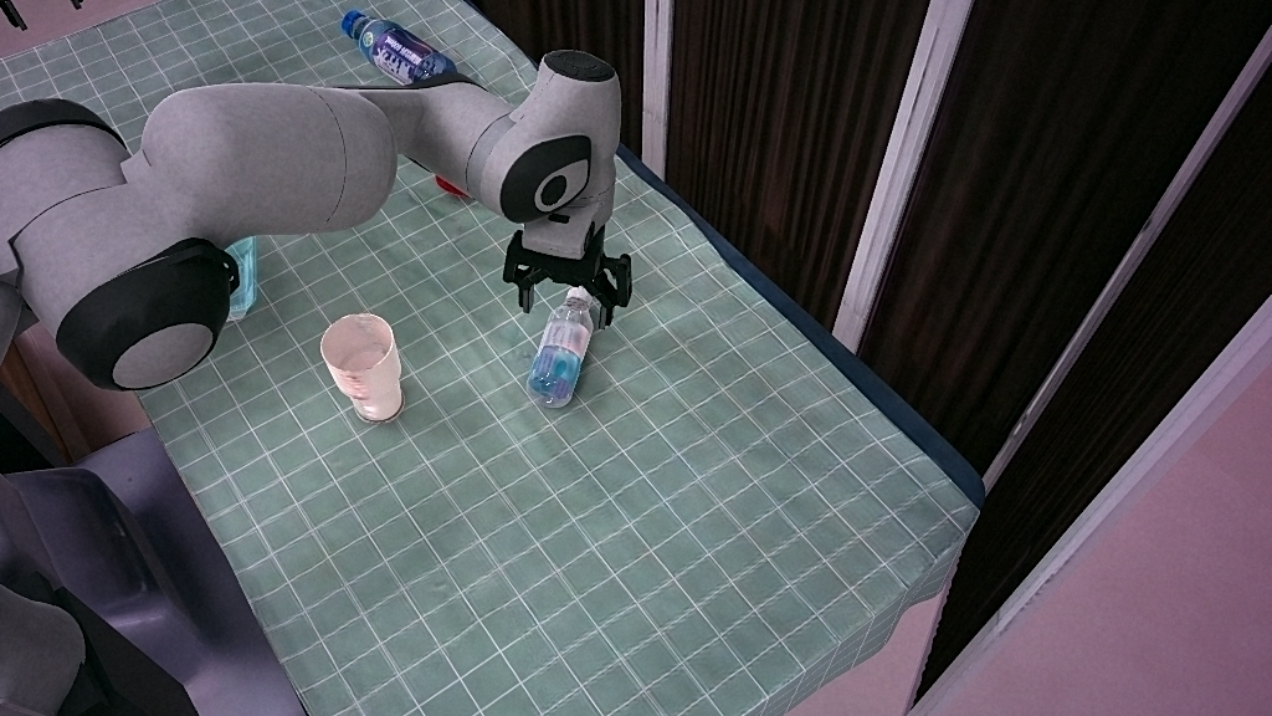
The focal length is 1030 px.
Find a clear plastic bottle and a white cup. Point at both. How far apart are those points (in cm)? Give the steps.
Clear plastic bottle: pixel (563, 362), depth ≈ 120.3 cm
White cup: pixel (350, 361), depth ≈ 118.8 cm
Gap in the image plane ≈ 24.4 cm
Depth gap = 120.3 - 118.8 = 1.5 cm
Distance = √(gap in the image plane² + depth gap²) = √(24.4² + 1.5²) = 24.4 cm
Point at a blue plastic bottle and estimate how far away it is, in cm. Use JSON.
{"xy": [406, 66], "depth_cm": 147.6}
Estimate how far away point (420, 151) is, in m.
0.984
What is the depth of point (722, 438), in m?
1.211
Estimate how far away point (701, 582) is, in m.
1.111
